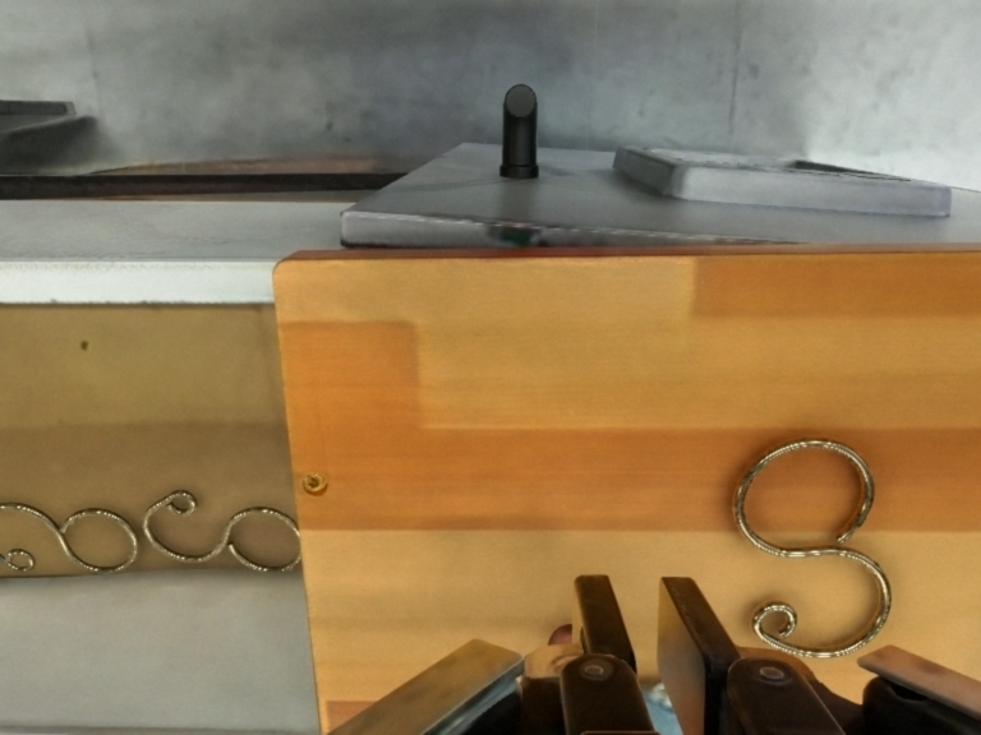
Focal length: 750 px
the metal hook at (133, 534) offset from gripper (L/R):
Left: 19.2 cm.
claw tip to the metal wire hook at (147, 530) distance:
25.0 cm.
the metal hook at (133, 534) forward offset from the fingertips along the approach axis:
16.2 cm.
the point at (401, 406) forward offset from the fingertips along the approach axis:
4.0 cm.
L/R of the point at (532, 231) w.r.t. gripper:
Left.
